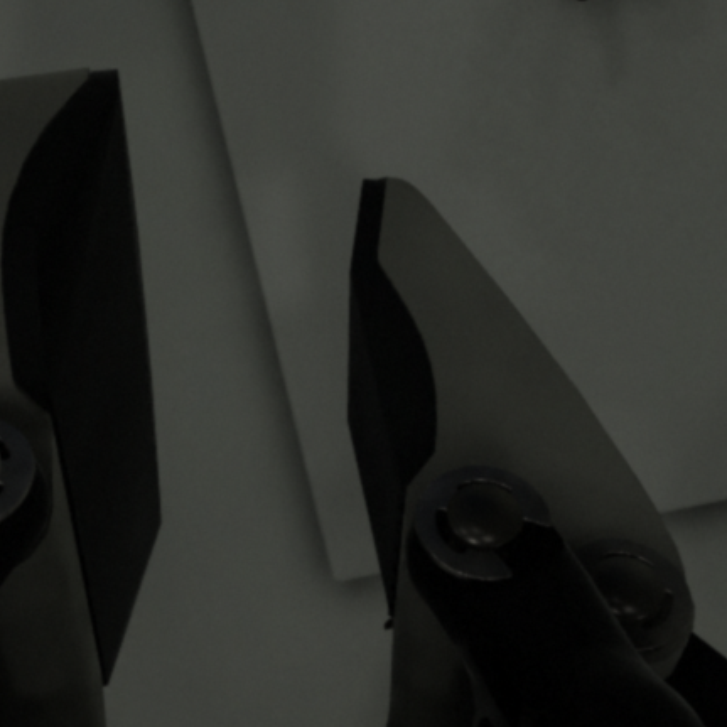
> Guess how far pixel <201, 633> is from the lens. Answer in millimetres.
291mm.
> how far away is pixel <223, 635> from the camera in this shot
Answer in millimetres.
290mm.
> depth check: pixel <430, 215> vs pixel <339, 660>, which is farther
Pixel <339, 660>.
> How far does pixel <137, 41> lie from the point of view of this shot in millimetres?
282mm.
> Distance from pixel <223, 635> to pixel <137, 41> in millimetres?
133mm.
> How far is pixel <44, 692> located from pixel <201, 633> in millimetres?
199mm.
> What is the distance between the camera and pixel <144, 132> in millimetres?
284mm.
